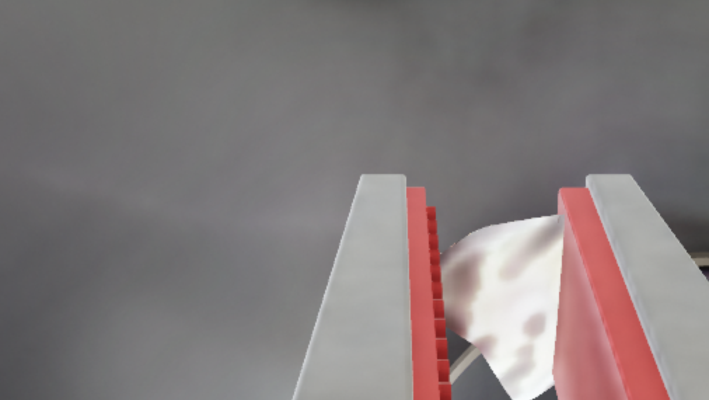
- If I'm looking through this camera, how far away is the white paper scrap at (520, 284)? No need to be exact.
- The white paper scrap at (520, 284) sits about 15 centimetres away.
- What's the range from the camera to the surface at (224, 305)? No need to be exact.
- It's 23 centimetres away.
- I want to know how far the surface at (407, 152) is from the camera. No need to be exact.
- 22 centimetres, roughly.
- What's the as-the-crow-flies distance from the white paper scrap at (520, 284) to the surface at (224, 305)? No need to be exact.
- That's roughly 10 centimetres.
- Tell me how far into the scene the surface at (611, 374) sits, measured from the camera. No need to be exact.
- Looks like 11 centimetres.
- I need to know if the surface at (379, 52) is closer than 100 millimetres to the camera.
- No
